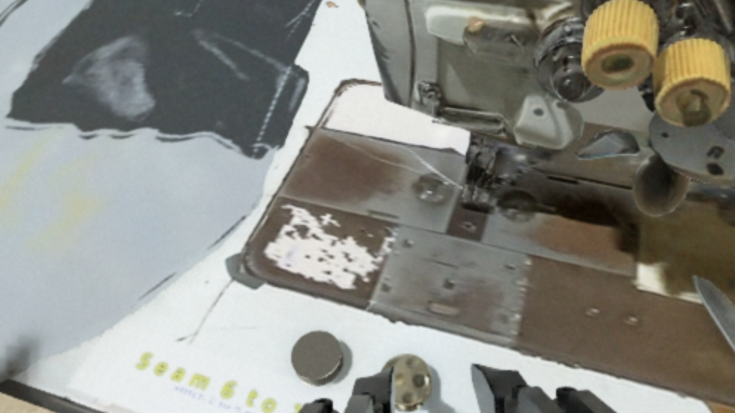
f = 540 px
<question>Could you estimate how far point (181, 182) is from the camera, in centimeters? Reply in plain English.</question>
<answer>Its depth is about 34.1 centimeters.</answer>
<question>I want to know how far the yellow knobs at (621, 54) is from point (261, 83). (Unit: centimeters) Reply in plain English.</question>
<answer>Somewhere around 31.1 centimeters.</answer>
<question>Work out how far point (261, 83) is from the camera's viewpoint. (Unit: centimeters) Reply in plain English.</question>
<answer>Approximately 40.9 centimeters.</answer>
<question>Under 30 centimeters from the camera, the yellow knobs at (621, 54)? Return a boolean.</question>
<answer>True</answer>
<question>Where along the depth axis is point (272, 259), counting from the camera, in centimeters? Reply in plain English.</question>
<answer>Point (272, 259) sits about 31.1 centimeters away.</answer>
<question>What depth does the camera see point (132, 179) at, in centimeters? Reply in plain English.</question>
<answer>Its depth is about 34.0 centimeters.</answer>
